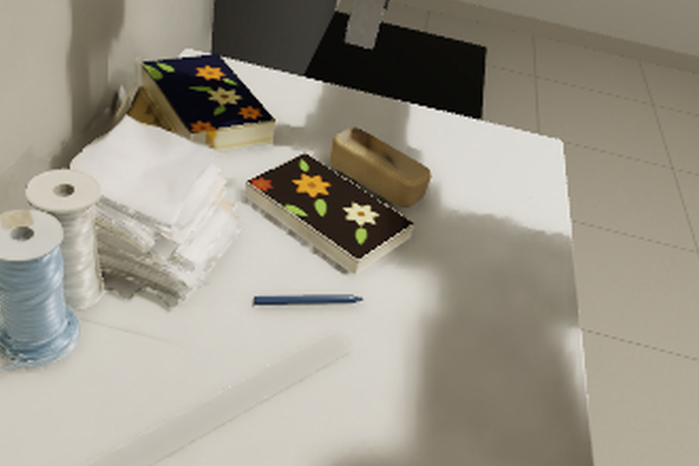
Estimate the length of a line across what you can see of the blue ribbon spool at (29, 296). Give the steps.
Real span ≈ 11.9 cm
Endpoints: (26, 210), (33, 366)
Span in the image = √((33 − 26)² + (366 − 210)²) = 156 px
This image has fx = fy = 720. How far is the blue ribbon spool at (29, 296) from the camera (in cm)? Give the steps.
Depth = focal length × real span ÷ span in the image = 720 × 11.9 ÷ 156 = 54.9 cm
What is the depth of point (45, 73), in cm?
67.7
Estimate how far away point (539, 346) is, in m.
0.636
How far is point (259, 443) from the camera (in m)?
0.522
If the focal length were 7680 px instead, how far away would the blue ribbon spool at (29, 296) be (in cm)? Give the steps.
Depth = focal length × real span ÷ span in the image = 7680 × 11.9 ÷ 156 = 585.8 cm
